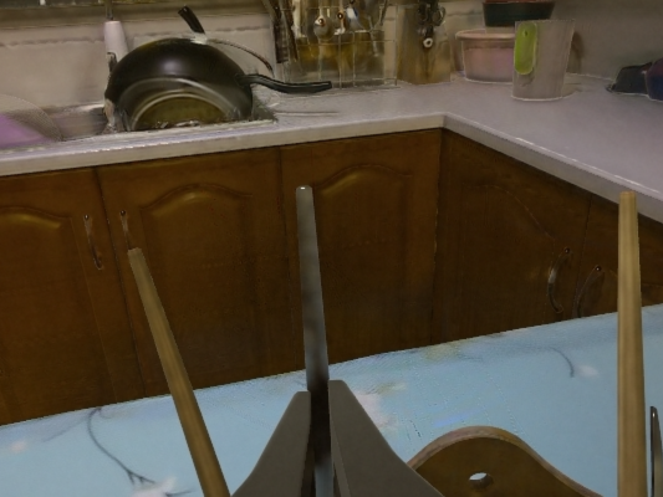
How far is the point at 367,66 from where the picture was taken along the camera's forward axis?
4.872 feet

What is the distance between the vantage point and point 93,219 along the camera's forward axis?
3.522 feet

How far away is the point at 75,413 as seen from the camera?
42.9cm

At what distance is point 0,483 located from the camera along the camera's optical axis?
361mm

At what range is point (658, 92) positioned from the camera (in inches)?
45.88

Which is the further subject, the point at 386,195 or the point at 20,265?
the point at 386,195

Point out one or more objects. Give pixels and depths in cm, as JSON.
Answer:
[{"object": "utensil rack", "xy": [337, 50], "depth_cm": 144.5}, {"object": "wok", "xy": [141, 96], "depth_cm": 109.8}, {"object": "bamboo chopstick", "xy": [630, 411], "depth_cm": 14.8}, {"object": "jug", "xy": [541, 55], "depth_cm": 120.5}, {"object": "silver fork", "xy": [656, 445], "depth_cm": 16.5}]

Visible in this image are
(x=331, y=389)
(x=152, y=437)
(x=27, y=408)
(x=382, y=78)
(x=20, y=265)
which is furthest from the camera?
(x=382, y=78)

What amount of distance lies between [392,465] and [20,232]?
1.152m

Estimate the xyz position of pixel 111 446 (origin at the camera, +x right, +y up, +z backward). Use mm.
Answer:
(-159, -143, -390)

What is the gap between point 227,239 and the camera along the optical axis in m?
1.166

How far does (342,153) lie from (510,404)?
81.6cm

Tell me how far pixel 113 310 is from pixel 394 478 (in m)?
1.195

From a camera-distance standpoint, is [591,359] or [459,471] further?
[591,359]

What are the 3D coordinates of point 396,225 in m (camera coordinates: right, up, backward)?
(0.149, 0.053, -1.265)

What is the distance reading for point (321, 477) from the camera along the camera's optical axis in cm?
11.2

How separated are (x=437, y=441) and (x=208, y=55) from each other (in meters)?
1.148

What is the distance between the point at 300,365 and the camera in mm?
1350
